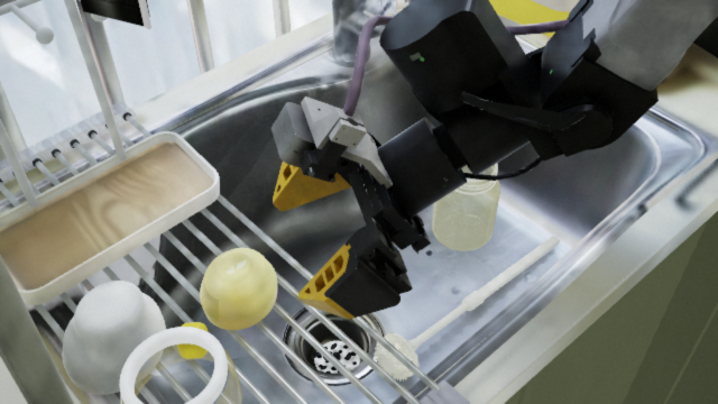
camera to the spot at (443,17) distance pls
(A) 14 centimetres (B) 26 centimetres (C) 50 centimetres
C
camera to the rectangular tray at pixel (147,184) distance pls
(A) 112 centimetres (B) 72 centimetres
B
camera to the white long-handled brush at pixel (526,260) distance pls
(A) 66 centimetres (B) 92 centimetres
B
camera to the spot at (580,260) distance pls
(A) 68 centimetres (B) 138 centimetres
A
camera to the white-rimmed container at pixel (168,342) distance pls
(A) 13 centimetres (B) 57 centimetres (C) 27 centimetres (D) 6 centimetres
B
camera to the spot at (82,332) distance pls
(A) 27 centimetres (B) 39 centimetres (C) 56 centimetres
C
